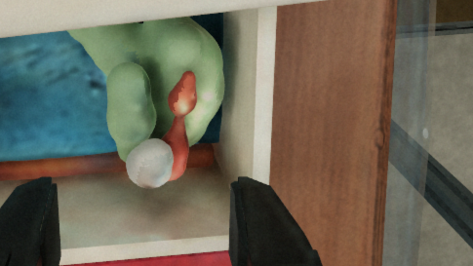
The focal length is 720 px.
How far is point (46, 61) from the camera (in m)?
0.24
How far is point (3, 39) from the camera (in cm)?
23.3
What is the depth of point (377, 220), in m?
0.33
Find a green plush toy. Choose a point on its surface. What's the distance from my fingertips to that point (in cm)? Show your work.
Where the fingertips would meet: at (145, 209), depth ≈ 20.1 cm
Green plush toy: at (143, 60), depth ≈ 21.9 cm
Forward = object depth − fingertip depth = 21.9 − 20.1 = 1.8 cm
Right of the fingertips ≈ -0.1 cm
Down from the fingertips ≈ -4.2 cm
Total distance = √(forward² + right² + down²) = √(1.8² + (-0.1)² + (-4.2)²) = 4.6 cm
